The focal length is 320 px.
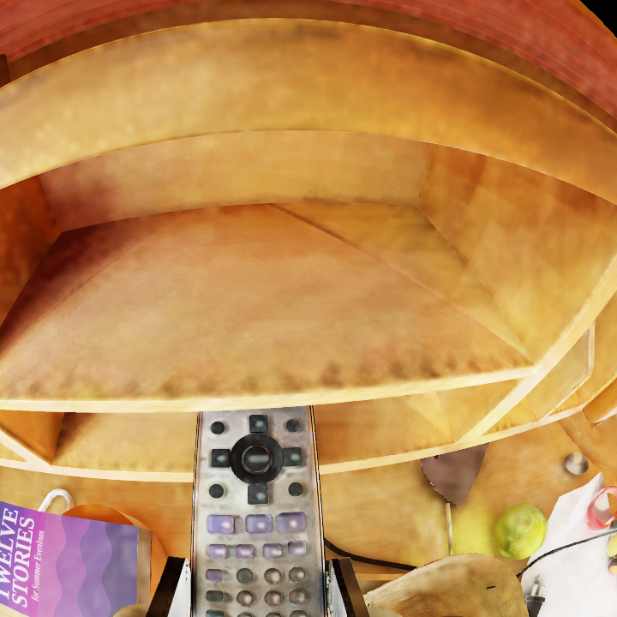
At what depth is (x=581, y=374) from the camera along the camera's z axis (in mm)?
149

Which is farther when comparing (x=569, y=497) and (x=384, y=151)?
(x=569, y=497)

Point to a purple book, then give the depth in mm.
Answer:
(30,579), 116 mm

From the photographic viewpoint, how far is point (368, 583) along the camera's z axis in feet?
0.607

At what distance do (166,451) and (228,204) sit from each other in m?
0.154

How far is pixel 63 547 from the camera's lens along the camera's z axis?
0.148 m

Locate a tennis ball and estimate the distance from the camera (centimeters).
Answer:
(520,522), 21.6 centimeters

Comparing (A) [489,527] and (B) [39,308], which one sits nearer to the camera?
(B) [39,308]

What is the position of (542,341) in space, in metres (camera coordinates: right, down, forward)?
(0.100, 0.011, 0.111)

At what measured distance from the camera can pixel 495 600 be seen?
18.4 cm

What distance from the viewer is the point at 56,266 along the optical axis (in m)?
0.142

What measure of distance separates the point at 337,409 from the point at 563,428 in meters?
0.419

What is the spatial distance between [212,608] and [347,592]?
50 millimetres

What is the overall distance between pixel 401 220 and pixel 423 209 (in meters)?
0.025

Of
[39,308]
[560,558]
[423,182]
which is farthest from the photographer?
[560,558]

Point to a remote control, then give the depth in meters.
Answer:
[252,593], 0.080 meters

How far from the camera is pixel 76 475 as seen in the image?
0.471 ft

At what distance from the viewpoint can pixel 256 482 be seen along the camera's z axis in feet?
0.357

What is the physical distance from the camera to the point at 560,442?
0.335 m

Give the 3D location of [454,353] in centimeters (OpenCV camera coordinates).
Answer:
(5.8, 1.6, 11.6)
